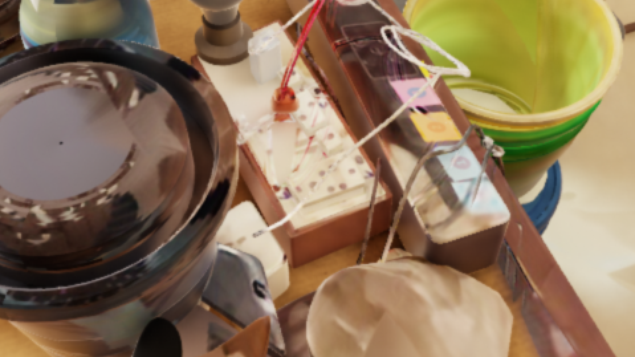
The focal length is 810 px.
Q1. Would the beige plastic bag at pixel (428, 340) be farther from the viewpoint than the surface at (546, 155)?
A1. no

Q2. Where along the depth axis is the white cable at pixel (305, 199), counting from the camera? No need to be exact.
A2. 22 inches

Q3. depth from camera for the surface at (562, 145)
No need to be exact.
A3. 41 inches

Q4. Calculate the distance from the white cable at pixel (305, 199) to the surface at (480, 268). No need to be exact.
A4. 7 inches

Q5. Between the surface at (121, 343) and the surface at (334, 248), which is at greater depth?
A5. the surface at (334, 248)

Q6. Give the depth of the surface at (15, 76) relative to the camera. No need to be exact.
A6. 22 inches

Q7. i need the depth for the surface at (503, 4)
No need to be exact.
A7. 46 inches

